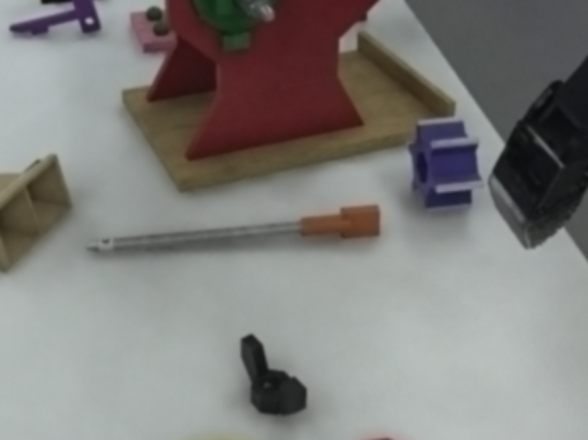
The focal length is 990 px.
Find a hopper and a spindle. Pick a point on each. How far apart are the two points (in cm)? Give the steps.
Hopper: at (16, 215), depth ≈ 71.4 cm
Spindle: at (343, 224), depth ≈ 72.1 cm
Difference across the image ≈ 23.7 cm
Depth difference = 72.1 − 71.4 = 0.7 cm
Distance = √(difference across the image² + depth difference²) = √(23.7² + 0.7²) = 23.7 cm
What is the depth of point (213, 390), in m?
0.589
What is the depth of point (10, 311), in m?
0.650
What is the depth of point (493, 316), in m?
0.653
